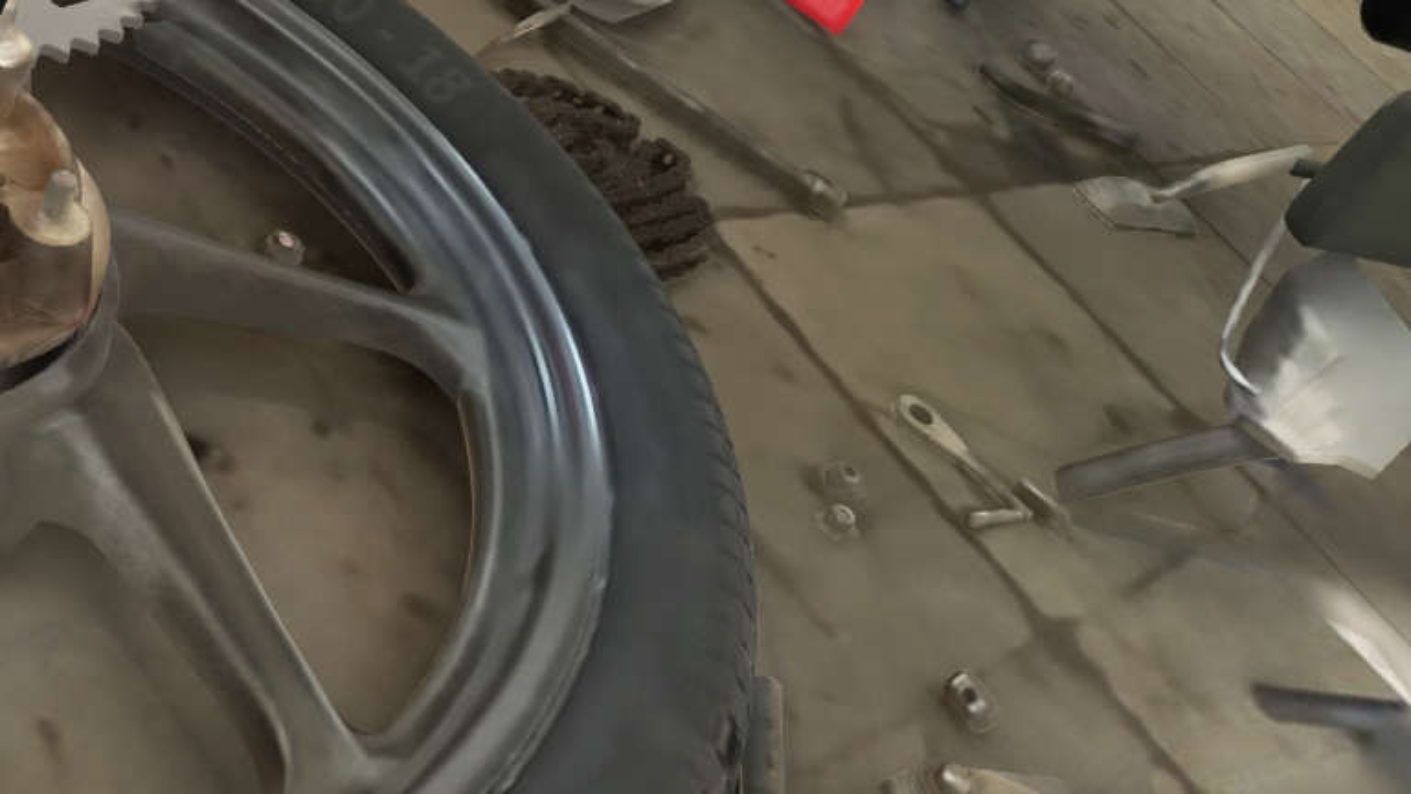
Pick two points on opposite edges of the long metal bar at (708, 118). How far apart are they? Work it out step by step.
True size ≈ 19.2 cm
Opposite edges: (562, 18), (841, 208)
Size in the image = √((841 - 562)² + (208 - 18)²) = 338 px
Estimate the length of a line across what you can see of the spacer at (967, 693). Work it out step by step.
True size ≈ 2.6 cm
Opposite edges: (954, 674), (991, 727)
Size in the image = √((991 - 954)² + (727 - 674)²) = 65 px
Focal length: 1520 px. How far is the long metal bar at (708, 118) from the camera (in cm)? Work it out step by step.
Depth = focal length · true size / size in the image = 1520 · 19.2 / 338 = 86.3 cm
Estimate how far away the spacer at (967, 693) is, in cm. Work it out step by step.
Depth = focal length · true size / size in the image = 1520 · 2.6 / 65 = 60.8 cm
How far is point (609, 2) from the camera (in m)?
0.893
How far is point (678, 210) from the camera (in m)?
0.792
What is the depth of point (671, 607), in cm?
47.3
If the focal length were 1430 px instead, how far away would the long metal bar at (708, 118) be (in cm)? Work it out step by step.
Depth = focal length · true size / size in the image = 1430 · 19.2 / 338 = 81.2 cm
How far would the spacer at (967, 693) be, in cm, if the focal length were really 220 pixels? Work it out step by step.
Depth = focal length · true size / size in the image = 220 · 2.6 / 65 = 8.8 cm
